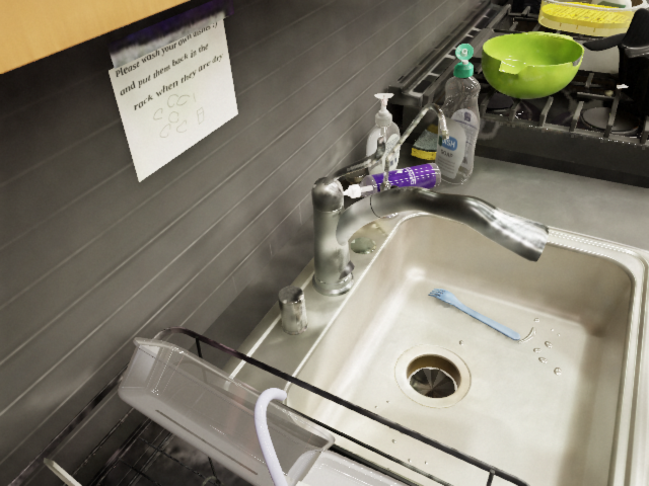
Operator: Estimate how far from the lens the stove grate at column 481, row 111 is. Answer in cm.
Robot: 101.2
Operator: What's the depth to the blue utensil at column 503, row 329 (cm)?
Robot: 85.7
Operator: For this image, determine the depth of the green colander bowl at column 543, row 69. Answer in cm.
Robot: 91.8
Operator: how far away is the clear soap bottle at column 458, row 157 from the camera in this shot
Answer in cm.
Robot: 94.1
